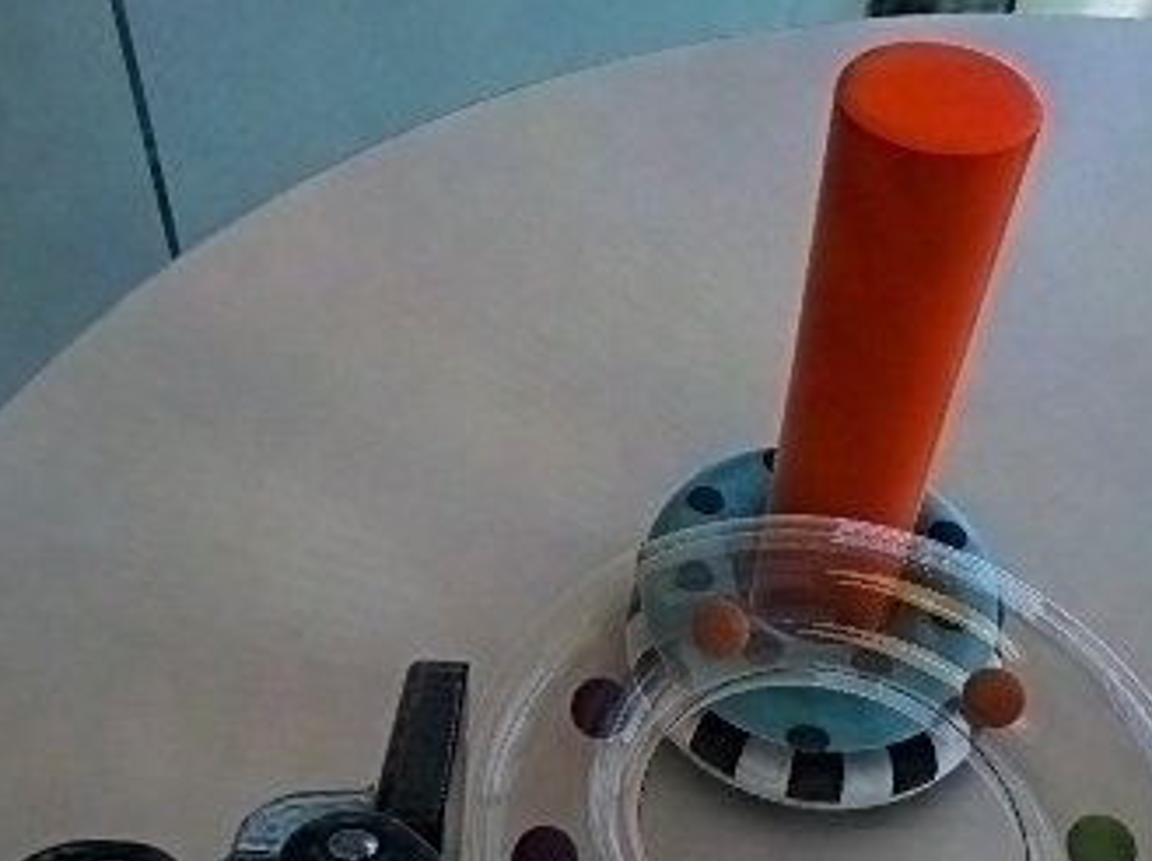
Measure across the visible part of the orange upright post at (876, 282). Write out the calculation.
Actual size ≈ 3.8 cm
Edges: (805, 271), (983, 300)
Size in the image = √((983 - 805)² + (300 - 271)²) = 180 px
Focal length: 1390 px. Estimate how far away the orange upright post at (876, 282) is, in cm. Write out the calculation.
Depth = focal length × actual size / size in the image = 1390 × 3.8 / 180 = 29.3 cm
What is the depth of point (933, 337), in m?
0.294
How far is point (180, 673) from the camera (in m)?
0.403
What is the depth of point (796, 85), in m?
0.636
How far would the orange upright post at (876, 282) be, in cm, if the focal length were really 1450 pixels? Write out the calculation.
Depth = focal length × actual size / size in the image = 1450 × 3.8 / 180 = 30.6 cm
